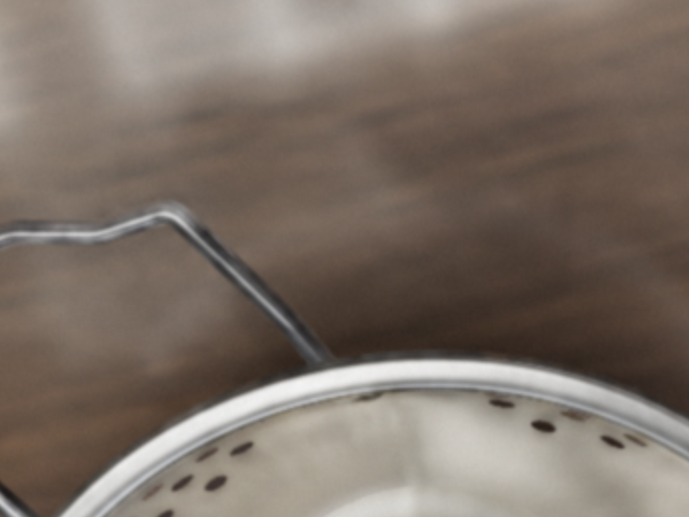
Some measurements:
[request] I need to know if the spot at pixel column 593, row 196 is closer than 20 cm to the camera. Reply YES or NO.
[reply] YES
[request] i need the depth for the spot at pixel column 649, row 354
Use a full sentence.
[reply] The estimated depth of the spot at pixel column 649, row 354 from the camera is 17.1 cm.
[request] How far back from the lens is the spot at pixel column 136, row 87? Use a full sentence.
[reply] The spot at pixel column 136, row 87 sits 16.6 cm from the camera.
